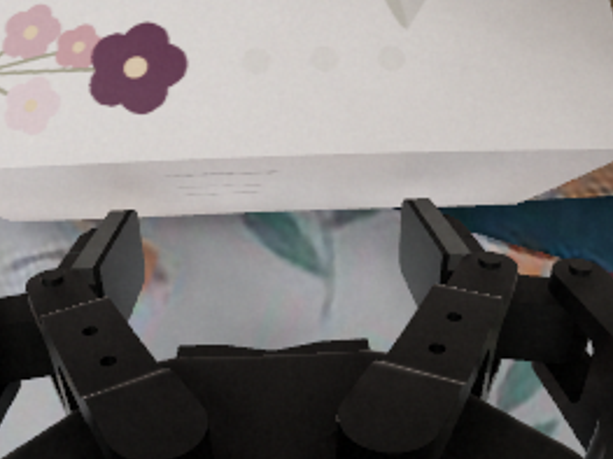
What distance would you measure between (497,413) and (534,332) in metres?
0.040

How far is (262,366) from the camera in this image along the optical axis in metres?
0.083

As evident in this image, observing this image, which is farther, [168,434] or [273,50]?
[273,50]

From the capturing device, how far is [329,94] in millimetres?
125

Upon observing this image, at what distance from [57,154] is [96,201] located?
0.048 metres

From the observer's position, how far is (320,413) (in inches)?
2.89

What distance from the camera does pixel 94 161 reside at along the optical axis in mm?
120

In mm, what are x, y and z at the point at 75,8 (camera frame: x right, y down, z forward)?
(-57, -55, 123)

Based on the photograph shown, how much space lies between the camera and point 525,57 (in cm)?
12.9

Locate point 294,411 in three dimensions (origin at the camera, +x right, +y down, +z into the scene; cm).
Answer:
(-0.1, 2.5, 7.4)

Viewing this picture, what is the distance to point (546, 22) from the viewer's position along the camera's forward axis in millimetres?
131

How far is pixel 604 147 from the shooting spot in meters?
0.128

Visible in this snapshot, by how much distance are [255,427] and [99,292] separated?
59 mm

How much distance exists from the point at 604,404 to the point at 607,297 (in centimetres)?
2.1

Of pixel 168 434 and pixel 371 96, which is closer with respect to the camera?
pixel 168 434

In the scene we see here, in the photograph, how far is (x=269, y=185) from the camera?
0.156 meters

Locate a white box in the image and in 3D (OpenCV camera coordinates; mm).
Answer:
(304, 3), at (0, -54, 127)

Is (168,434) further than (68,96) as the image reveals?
No
